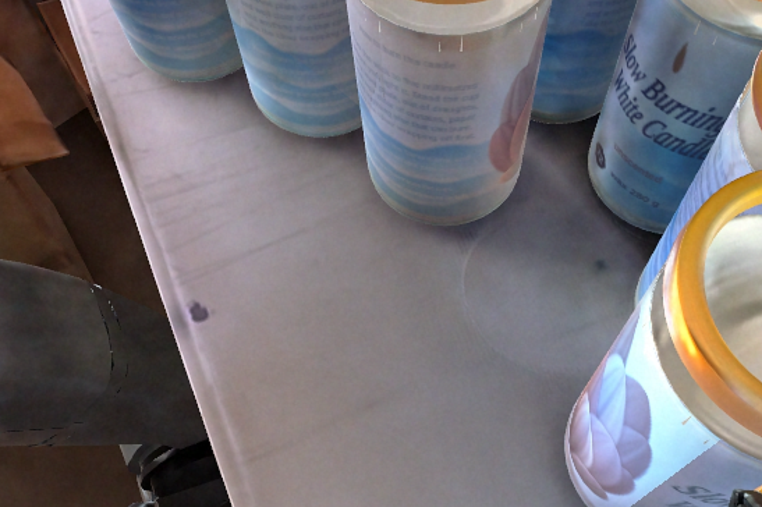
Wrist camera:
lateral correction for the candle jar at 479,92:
Right
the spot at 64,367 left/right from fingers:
196 mm left
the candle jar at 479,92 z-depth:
278 mm
